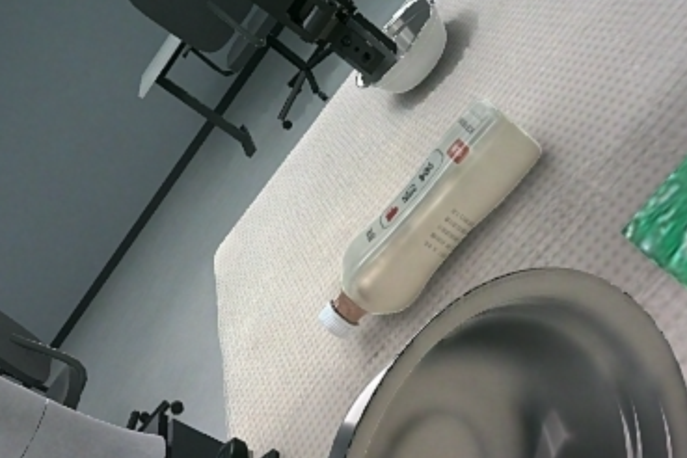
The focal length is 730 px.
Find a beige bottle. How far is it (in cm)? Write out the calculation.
Location: (499, 144)
Opposite edges: (398, 193), (457, 245)
Size in pixels = sqrt((457 - 398)**2 + (245 - 193)**2) = 79 px
Actual size ~ 6.1 cm
Depth = focal length * actual size / size in pixels = 730 * 6.1 / 79 = 56.4 cm
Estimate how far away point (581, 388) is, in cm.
22.8
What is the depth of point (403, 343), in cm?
56.9
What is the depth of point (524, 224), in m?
0.523
